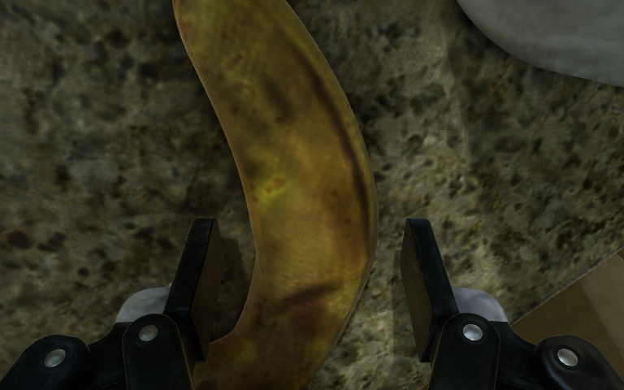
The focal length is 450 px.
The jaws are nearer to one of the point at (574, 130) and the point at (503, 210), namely the point at (503, 210).
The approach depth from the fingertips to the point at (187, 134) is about 0.7 inches.
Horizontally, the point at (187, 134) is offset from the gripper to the left.
